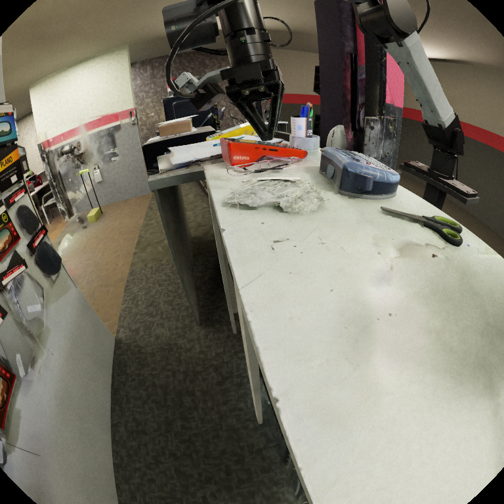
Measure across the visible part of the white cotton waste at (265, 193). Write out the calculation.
Actual size ≈ 13.3 cm
Edges: (229, 192), (323, 197)
Size in the image = √((323 - 229)² + (197 - 192)²) = 94 px
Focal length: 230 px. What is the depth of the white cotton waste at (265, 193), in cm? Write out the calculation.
Depth = focal length × actual size / size in the image = 230 × 13.3 / 94 = 32.5 cm
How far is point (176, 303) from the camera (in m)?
1.710
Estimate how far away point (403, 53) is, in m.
0.212
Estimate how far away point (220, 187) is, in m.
0.387
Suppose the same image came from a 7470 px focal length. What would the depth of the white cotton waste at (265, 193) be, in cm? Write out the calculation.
Depth = focal length × actual size / size in the image = 7470 × 13.3 / 94 = 1056.9 cm
